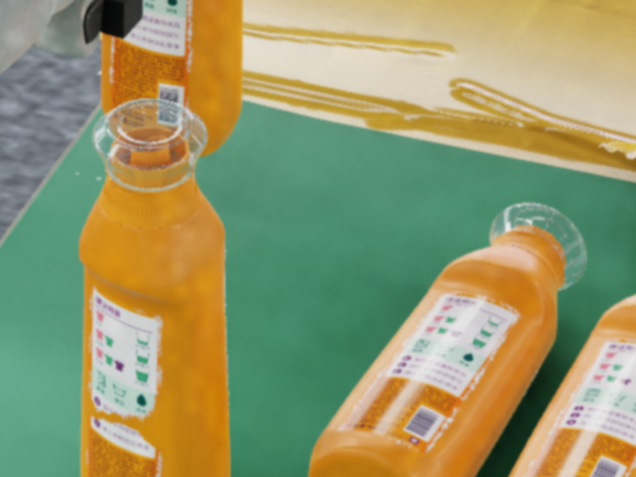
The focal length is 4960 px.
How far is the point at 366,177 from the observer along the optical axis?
10.513 feet

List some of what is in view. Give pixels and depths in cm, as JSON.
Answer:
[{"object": "orange bottle", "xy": [466, 373], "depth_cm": 293.4}]

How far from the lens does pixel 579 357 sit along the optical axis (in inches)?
116.92

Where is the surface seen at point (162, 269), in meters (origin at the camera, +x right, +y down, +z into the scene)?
(-0.087, 0.017, 2.751)

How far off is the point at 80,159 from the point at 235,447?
31.6cm

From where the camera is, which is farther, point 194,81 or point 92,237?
point 194,81

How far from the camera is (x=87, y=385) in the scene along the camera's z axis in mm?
2846

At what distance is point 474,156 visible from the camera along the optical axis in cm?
322.8

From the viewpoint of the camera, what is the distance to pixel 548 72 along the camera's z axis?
330.3 centimetres

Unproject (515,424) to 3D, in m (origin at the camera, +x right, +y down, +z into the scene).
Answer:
(0.119, 0.112, 2.997)

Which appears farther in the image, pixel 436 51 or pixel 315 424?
pixel 436 51

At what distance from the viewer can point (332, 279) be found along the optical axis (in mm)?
3113

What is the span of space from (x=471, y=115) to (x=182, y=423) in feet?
1.681

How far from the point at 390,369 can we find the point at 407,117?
0.360 metres

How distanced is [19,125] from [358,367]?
4.858 feet

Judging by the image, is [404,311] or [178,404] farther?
[404,311]

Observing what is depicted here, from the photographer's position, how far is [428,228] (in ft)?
10.369

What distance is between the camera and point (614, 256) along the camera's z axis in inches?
123.69
